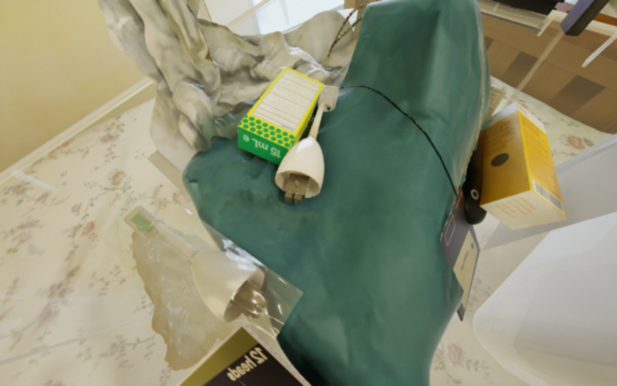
<question>Estimate the camera's range to the yellow box @ <292, 111>.
A) 77 cm
B) 20 cm
C) 39 cm</question>
<answer>B</answer>
<question>Quick check: how far is the yellow box @ <292, 111> from the surface at <181, 75>?
A) 3 cm
B) 22 cm
C) 6 cm
D) 11 cm</question>
<answer>D</answer>
<question>Estimate the distance that separates the surface at <326, 191> and the surface at <402, 243>.
A) 4 cm
B) 3 cm
C) 7 cm</question>
<answer>C</answer>
<question>From where this photo was taken, how far away is the orange box @ <536, 187>?
A) 19 cm
B) 36 cm</question>
<answer>A</answer>
<question>Please estimate how far the orange box @ <536, 187> lies from the surface at <301, 106>.
A) 36 cm
B) 13 cm
C) 8 cm
D) 22 cm</question>
<answer>D</answer>
<question>Can you tell how far the surface at <505, 202> is from the camera?
A) 20 cm
B) 70 cm
C) 37 cm</question>
<answer>A</answer>
